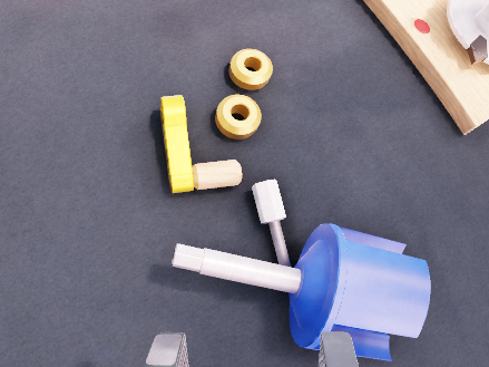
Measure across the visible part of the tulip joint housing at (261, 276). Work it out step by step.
Physical span ≈ 12.0 cm
Endpoints: (171, 261), (428, 304)
Apparent span = sqrt((428 - 171)^2 + (304 - 261)^2) = 261 px
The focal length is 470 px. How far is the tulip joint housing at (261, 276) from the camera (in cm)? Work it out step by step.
Depth = focal length * physical span / apparent span = 470 * 12.0 / 261 = 21.6 cm
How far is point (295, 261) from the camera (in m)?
0.262
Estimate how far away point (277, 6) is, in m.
0.290
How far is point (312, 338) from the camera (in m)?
0.213
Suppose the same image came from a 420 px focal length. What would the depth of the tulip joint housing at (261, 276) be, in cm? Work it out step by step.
Depth = focal length * physical span / apparent span = 420 * 12.0 / 261 = 19.3 cm
